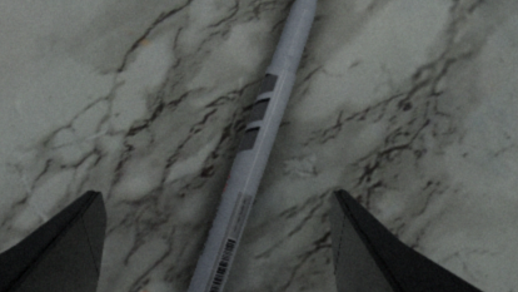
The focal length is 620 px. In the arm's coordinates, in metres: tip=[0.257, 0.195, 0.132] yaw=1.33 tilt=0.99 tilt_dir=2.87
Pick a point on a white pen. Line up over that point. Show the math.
White pen: at (217, 272)
Going straight down, the gripper lands at: (218, 185)
Gap right in the image ≈ -0.001 m
Gap up in the image ≈ -0.026 m
Image right, in the arm's axes = (cos(yaw), sin(yaw)) = (cos(1.33), sin(1.33)) = (0.238, 0.971)
Image up, in the arm's axes = (-sin(yaw), cos(yaw)) = (-0.971, 0.238)
Move = gap right · image right + gap up · image up = -0.001 · (0.238, 0.971) + (-0.026) · (-0.971, 0.238) = (0.025, -0.007) m
Goal = tip + move = (0.257, 0.195) + (0.025, -0.007) = (0.282, 0.188) m
Length of the move = √(0.025² + (-0.007)²) = 0.026 m
Lined up before the move (within 0.02 m)? 0.026 ≥ 0.02, so no
